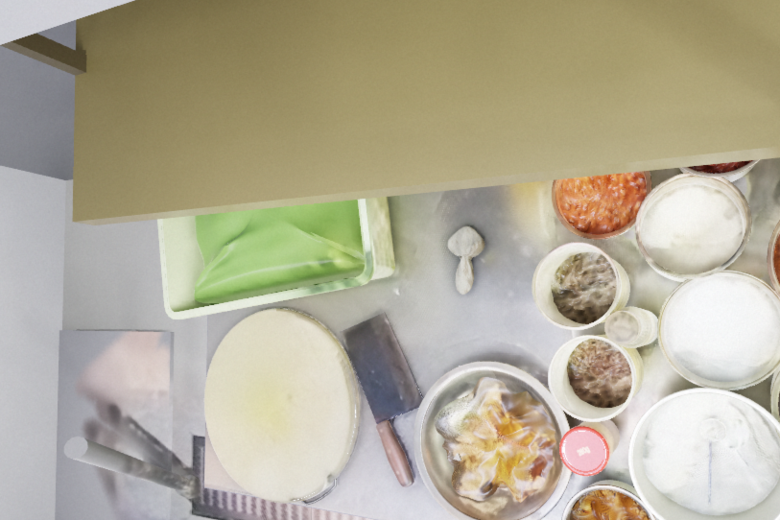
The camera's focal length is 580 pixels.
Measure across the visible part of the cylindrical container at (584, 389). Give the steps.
Actual span ≈ 11.7 cm
Opposite edges: (551, 359), (633, 396)
Span in pixels = √((633 - 551)² + (396 - 359)²) = 90 px
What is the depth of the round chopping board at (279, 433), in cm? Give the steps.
Actual span ≈ 37.9 cm
Opposite edges: (273, 501), (291, 309)
Span in pixels = √((291 - 273)² + (501 - 309)²) = 193 px
Distance = focal length · actual span / span in pixels = 580 · 37.9 / 193 = 113.9 cm
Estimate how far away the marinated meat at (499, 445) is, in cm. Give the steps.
Actual span ≈ 20.0 cm
Opposite edges: (480, 379), (515, 498)
Span in pixels = √((515 - 480)² + (498 - 379)²) = 124 px
Distance = focal length · actual span / span in pixels = 580 · 20.0 / 124 = 93.5 cm
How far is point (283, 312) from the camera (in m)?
1.137
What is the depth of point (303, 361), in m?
1.114
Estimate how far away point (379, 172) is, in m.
0.721
